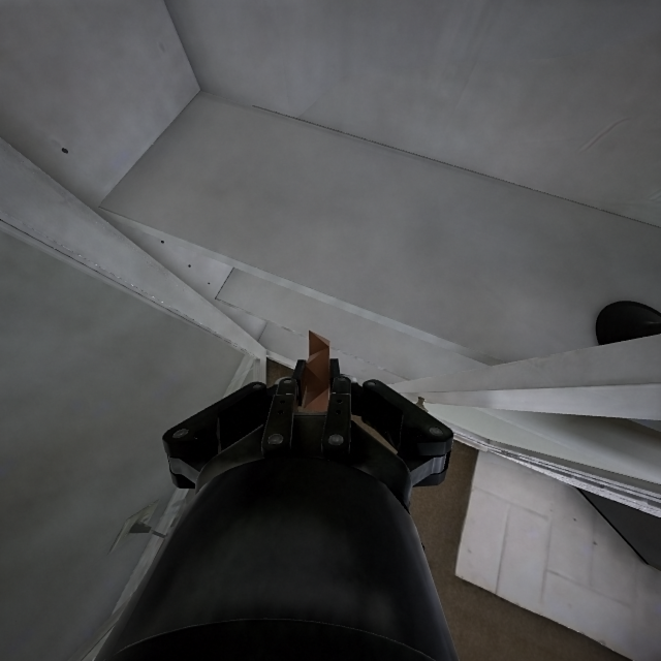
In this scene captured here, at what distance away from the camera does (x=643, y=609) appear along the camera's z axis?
790 mm

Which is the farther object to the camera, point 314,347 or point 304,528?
point 314,347

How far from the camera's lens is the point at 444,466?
0.106m

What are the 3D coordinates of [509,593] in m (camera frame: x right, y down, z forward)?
(0.638, 0.936, 0.797)

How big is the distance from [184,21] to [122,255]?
1.014 feet

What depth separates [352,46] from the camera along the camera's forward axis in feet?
0.816

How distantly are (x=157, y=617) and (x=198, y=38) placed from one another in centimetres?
52.4

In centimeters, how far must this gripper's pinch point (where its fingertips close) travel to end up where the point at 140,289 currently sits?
28.4

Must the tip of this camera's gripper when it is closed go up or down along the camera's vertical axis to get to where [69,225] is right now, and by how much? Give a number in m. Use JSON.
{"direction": "up", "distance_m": 0.138}

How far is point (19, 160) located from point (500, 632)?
157.4 centimetres

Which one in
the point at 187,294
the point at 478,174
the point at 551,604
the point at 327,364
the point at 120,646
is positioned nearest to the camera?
the point at 120,646

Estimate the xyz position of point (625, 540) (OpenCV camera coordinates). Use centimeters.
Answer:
(110.2, 78.6, 83.7)

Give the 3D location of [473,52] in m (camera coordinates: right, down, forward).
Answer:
(0.141, -0.274, 0.220)

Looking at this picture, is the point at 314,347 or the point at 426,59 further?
the point at 426,59

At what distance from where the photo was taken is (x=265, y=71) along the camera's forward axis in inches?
11.81

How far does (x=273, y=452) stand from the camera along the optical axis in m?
0.087

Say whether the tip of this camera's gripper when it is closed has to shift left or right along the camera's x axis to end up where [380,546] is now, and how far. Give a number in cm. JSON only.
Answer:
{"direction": "right", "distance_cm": 2.1}

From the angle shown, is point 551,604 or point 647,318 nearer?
point 647,318

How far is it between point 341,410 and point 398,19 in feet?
1.205

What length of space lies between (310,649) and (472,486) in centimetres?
117.7

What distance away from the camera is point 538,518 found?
2.821 ft

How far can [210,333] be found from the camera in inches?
20.02

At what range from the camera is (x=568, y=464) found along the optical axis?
0.516 metres

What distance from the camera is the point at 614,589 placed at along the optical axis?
0.805m

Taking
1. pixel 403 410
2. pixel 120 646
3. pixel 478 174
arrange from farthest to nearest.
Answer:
pixel 478 174 → pixel 403 410 → pixel 120 646

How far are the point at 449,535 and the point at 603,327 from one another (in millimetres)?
1002

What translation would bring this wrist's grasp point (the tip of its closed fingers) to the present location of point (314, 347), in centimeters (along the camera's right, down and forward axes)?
(-0.4, -1.9, 0.9)
